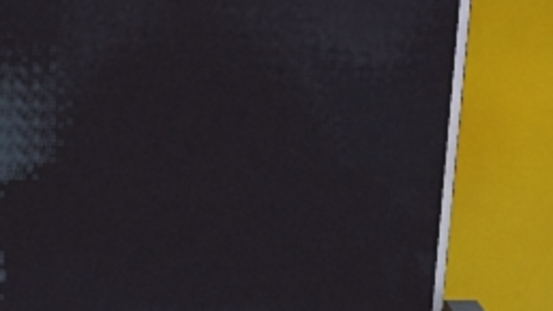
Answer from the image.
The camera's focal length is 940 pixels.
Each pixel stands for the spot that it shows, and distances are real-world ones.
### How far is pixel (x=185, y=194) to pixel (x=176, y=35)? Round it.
2 centimetres

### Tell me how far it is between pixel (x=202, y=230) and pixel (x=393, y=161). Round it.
3 centimetres

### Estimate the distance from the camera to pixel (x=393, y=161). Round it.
13 centimetres

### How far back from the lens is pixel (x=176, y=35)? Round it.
13 centimetres

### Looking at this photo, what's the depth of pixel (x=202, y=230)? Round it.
13 centimetres

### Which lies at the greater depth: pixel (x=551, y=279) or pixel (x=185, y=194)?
Pixel (x=551, y=279)

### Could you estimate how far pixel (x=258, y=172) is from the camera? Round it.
13 centimetres

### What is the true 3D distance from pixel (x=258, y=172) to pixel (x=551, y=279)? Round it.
10 centimetres

